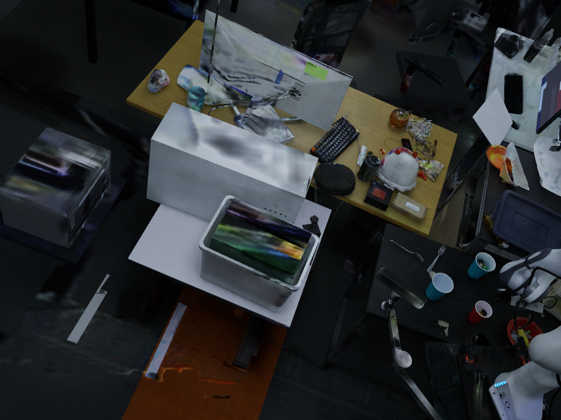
1. Is the black keyboard at pixel 343,132 more distant from the camera than 6 m? Write 1 for yes and 0 for no.
0
2. What distance is the spot at pixel 259,117 from the camera at?
2.90 m
3. how far away is the blue cup at pixel 490,265 from the camera in this shot
2.65 m
4. How far are the black keyboard at pixel 343,132 and the white box at pixel 235,167 from each other?
0.84 m
